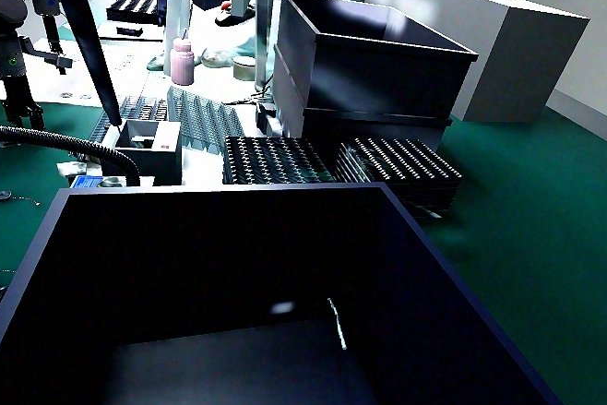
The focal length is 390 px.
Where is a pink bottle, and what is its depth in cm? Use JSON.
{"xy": [183, 53], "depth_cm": 129.3}
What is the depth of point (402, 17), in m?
1.262
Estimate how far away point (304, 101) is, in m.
0.934
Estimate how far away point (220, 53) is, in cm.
153.7
